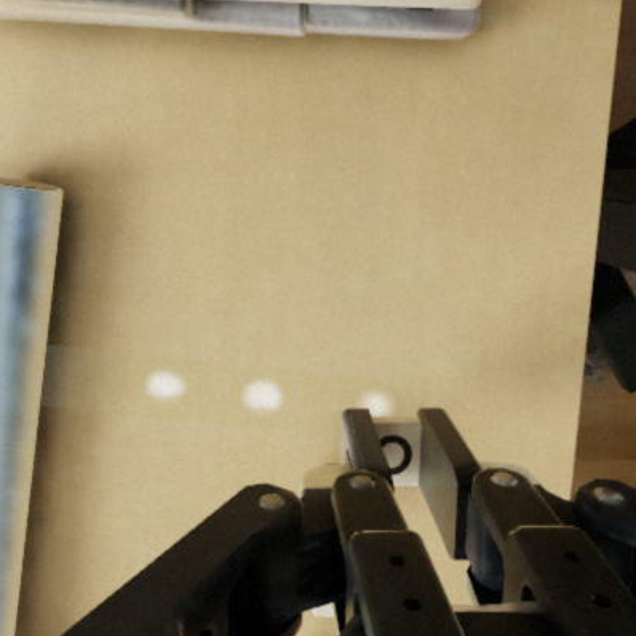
dist point (x=582, y=441) to point (x=361, y=569) in cm? Roughly is fine.
approx. 108 centimetres
hey which is further back, point (x=361, y=569) or point (x=63, y=612)
point (x=63, y=612)
Where along the depth axis is point (x=381, y=227), counting from the camera in cm? Roughly is fine.
approx. 19 centimetres
Can you see whether point (x=582, y=441) or point (x=69, y=595) is farther from the camera?
point (x=582, y=441)
Point (x=35, y=611) — depth in cm? Roughly is fine.
approx. 21 centimetres
Distance of point (x=189, y=441) from the lens in cm? Roughly is fine.
approx. 20 centimetres
